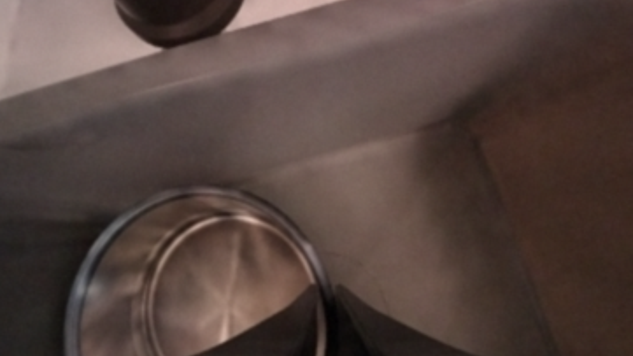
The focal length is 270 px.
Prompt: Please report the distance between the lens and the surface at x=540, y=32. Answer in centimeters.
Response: 7.6 centimeters

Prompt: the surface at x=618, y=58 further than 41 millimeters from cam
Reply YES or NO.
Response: YES

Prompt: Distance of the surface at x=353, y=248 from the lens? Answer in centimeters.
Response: 12.0 centimeters

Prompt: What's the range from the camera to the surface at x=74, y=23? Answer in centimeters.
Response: 8.6 centimeters

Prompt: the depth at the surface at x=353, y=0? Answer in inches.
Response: 2.7 inches

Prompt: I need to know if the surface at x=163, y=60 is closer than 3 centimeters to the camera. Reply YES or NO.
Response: NO

